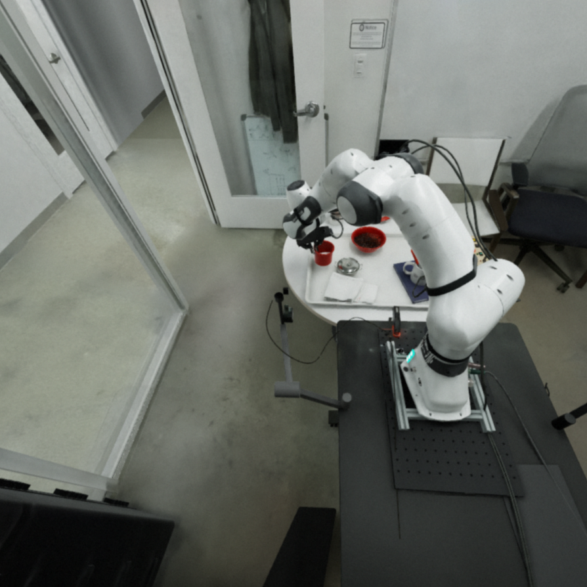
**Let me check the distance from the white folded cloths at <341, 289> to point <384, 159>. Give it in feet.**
2.2

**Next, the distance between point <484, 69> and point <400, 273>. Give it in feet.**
4.7

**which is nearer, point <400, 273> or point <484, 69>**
point <400, 273>

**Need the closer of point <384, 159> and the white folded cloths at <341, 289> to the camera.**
point <384, 159>

